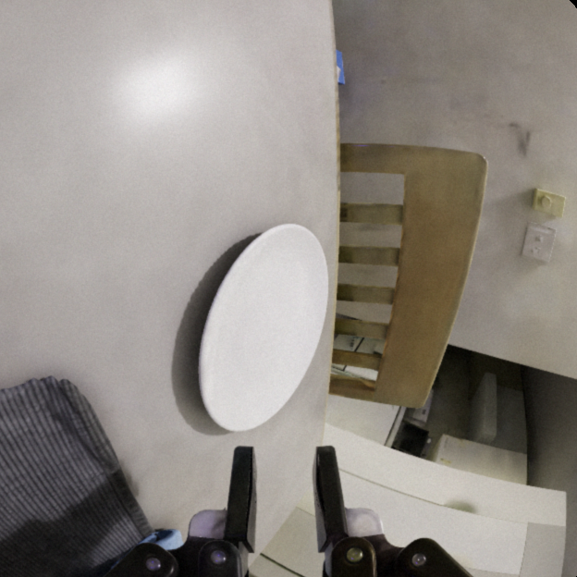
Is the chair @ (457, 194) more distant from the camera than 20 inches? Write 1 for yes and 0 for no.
0

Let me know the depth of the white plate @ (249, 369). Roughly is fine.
7 inches.

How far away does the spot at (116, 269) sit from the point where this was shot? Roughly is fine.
4 inches.

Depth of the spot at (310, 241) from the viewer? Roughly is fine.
7 inches.

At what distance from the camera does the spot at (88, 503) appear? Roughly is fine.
3 inches.

